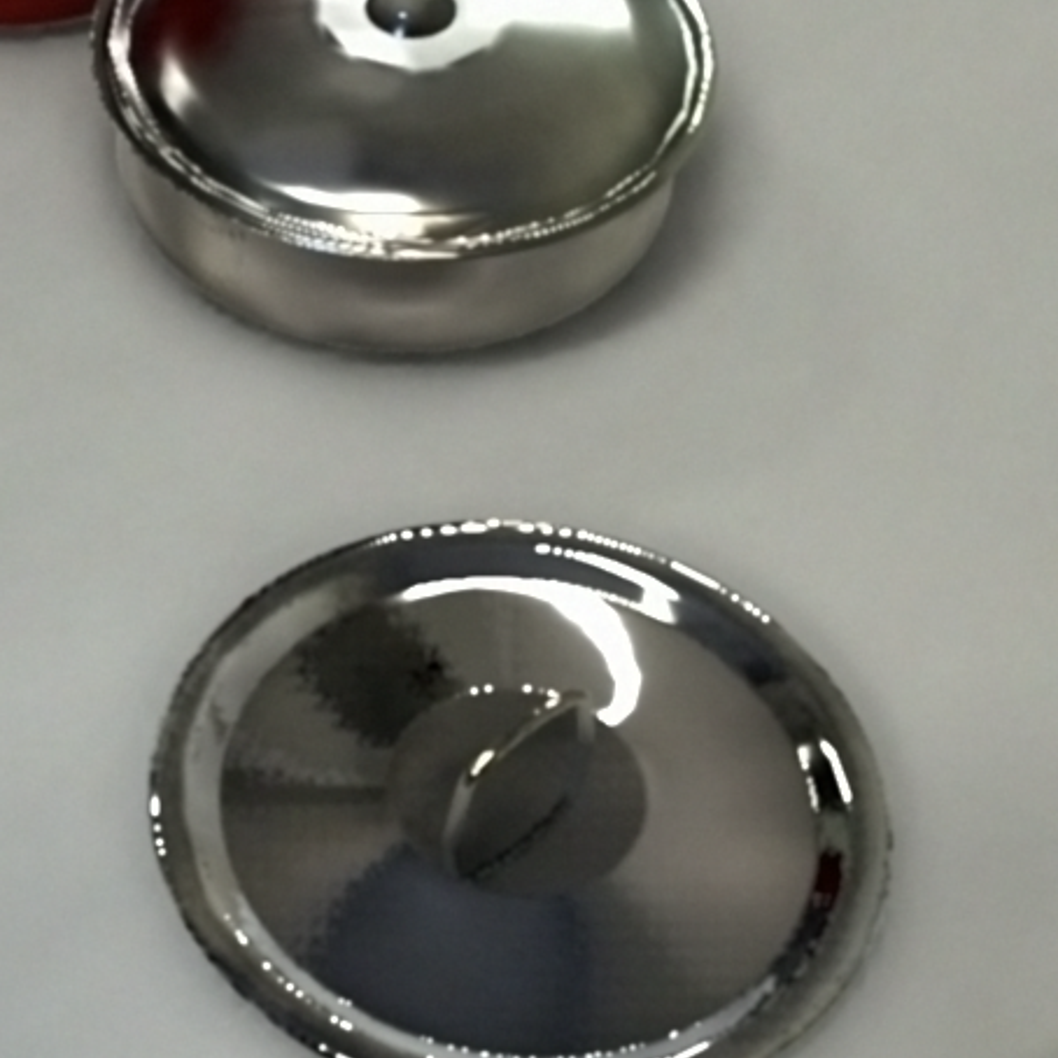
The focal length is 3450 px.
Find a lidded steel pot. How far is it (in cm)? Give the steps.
Pixel: (562, 110)
Edge pixels: (105, 27), (715, 91)
Size in pixels = sqrt((715 - 105)^2 + (91 - 27)^2) = 613 px
Real size ≈ 9.6 cm
Depth = focal length * real size / size in pixels = 3450 * 9.6 / 613 = 54.0 cm
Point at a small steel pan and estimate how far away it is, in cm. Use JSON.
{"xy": [273, 299], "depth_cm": 52.9}
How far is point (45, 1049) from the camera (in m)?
0.443
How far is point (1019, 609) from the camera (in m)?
0.495
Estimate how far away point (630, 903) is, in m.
0.454
